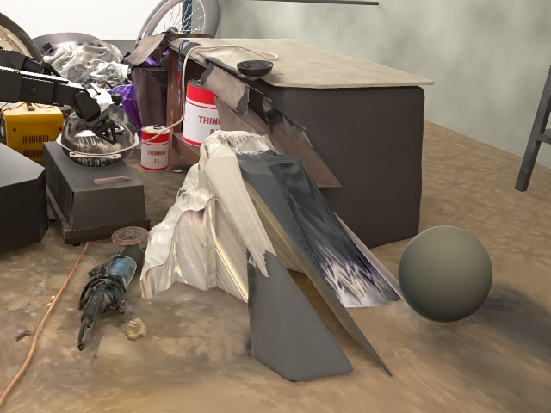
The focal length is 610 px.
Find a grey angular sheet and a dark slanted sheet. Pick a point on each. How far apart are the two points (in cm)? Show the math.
Grey angular sheet: at (292, 329), depth ≈ 151.1 cm
Dark slanted sheet: at (355, 276), depth ≈ 181.0 cm
Offset across the image ≈ 21.7 cm
Depth offset = 181.0 - 151.1 = 29.9 cm
Straight-line distance = √(offset across the image² + depth offset²) = √(21.7² + 29.9²) = 36.9 cm
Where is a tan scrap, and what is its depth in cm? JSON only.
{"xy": [133, 325], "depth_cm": 160.0}
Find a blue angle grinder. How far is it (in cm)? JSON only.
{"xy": [126, 263], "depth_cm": 174.4}
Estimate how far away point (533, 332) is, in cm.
178.5
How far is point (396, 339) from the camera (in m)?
1.68
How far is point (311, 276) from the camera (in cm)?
166.2
